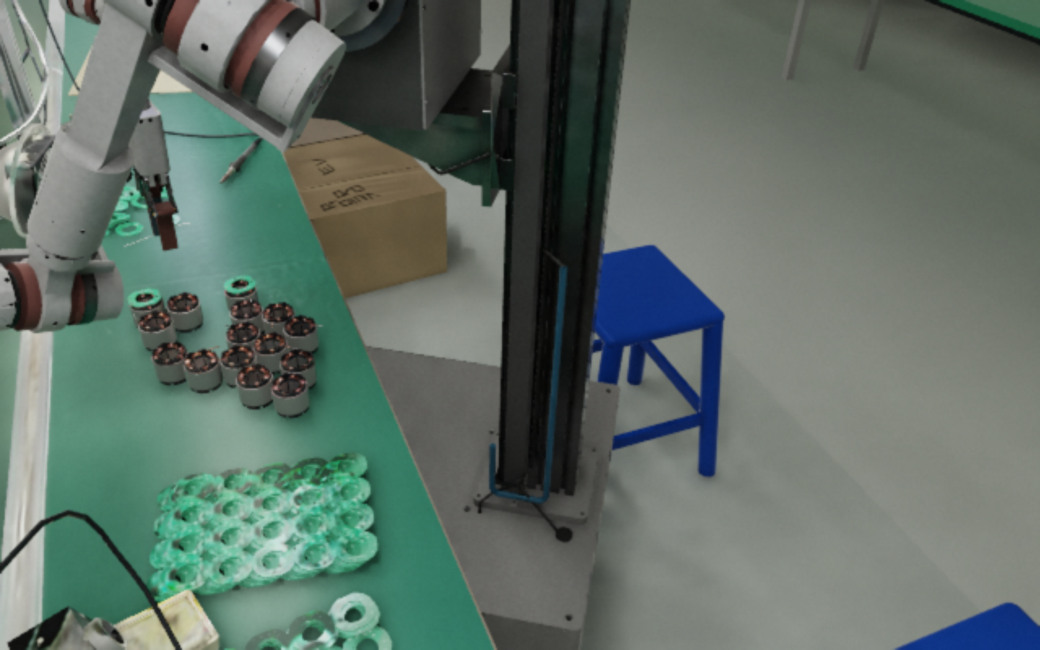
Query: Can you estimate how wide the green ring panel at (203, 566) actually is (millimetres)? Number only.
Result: 204
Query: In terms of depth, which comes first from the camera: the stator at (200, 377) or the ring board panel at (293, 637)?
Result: ring board panel
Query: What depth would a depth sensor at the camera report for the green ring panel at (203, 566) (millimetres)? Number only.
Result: 861
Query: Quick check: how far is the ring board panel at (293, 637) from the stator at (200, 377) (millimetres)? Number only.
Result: 403
